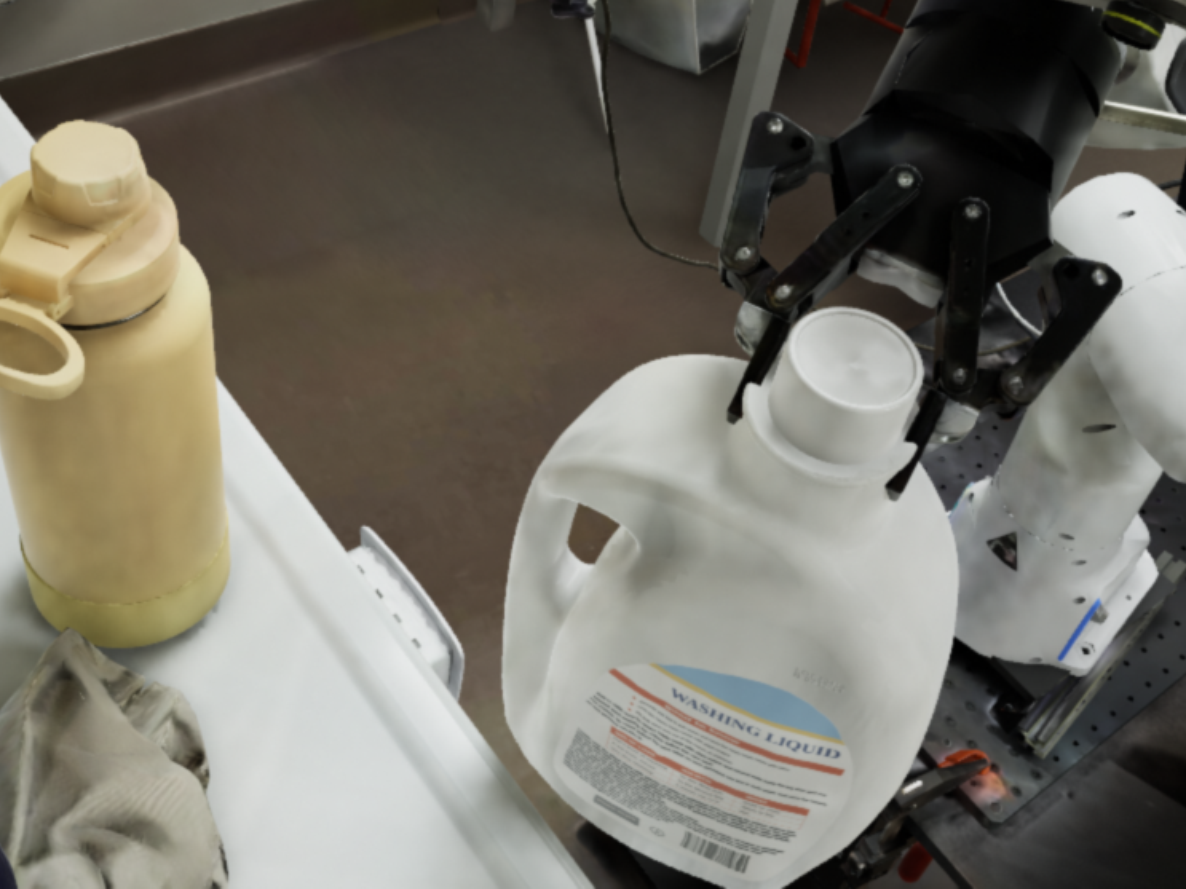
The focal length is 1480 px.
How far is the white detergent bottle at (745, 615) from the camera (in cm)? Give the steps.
Actual span ≈ 18.3 cm
Opposite edges: (516, 530), (939, 688)
Span in the image = √((939 - 516)² + (688 - 530)²) = 452 px
Depth = focal length × actual span / span in the image = 1480 × 18.3 / 452 = 59.9 cm
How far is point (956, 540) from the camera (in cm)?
124.1
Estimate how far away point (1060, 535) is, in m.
1.134
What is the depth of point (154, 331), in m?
0.582
